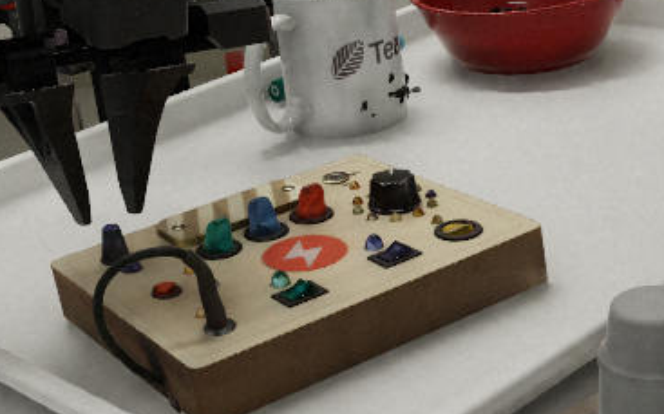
Question: Is the mug at pixel <321, 91> in excess of 1.5 m from the lens?
Answer: no

Question: Measure the straight-line distance from pixel <294, 244> to the mug at pixel <321, 91>. (Unit: m) No need to be exact.
Answer: ~0.24 m

Question: If I'm looking through this camera, how far away is pixel <411, 152> in m? No need to be exact.
Answer: ~0.85 m

Question: What is the distance between the camera and pixel <382, 320> in m? No need to be exact.
Answer: ~0.61 m

Question: Range to pixel <310, 254> in m? No need to be exact.
Answer: ~0.65 m

Question: Range to pixel <294, 244> in m? No need to be exact.
Answer: ~0.66 m

Question: How far away does pixel <507, 310> sit from the point where this was shot in m? No need to be exact.
Answer: ~0.64 m

